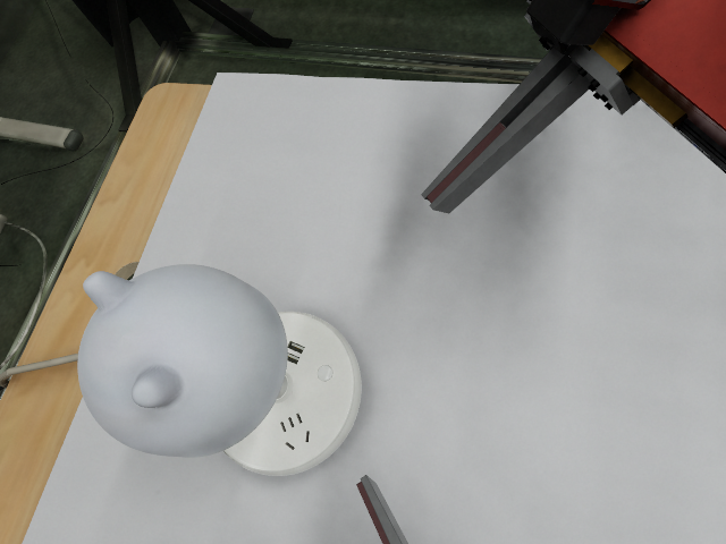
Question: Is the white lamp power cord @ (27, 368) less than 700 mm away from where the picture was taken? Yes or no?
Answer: Yes.

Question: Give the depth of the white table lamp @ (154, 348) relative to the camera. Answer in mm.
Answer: Around 164 mm.

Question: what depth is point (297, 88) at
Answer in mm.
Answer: Around 468 mm.

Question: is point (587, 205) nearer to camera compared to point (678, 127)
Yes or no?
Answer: No.

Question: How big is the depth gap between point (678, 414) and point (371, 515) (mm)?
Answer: Around 94 mm.

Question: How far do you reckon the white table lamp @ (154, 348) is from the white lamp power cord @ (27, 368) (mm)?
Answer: Around 319 mm.

